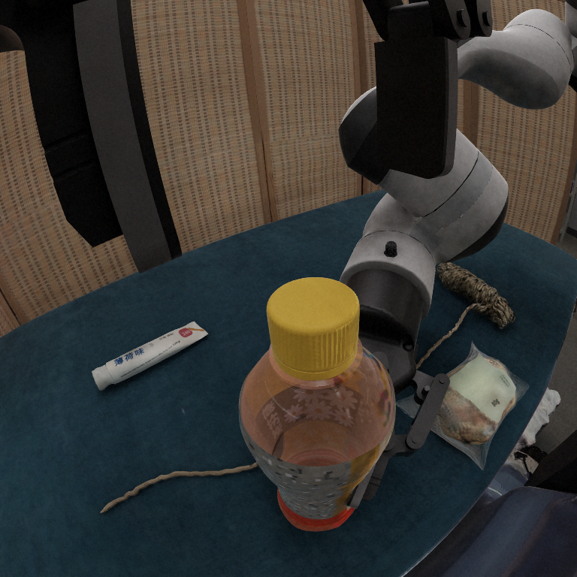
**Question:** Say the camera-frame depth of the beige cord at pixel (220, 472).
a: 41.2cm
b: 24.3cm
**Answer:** b

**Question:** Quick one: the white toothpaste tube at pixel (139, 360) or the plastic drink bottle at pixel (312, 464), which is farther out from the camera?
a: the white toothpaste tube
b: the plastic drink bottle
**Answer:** a

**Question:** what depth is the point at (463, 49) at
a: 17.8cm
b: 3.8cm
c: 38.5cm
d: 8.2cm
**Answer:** a

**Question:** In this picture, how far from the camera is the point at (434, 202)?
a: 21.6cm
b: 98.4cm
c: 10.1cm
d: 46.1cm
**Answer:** a

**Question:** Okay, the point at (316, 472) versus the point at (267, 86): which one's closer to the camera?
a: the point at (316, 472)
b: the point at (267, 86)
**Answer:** a

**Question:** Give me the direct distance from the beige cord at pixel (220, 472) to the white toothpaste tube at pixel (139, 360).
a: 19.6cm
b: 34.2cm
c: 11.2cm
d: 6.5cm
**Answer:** a

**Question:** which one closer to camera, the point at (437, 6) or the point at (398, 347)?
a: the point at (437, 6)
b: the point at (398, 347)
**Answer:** a

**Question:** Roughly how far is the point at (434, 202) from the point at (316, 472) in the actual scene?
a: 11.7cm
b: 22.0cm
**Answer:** b

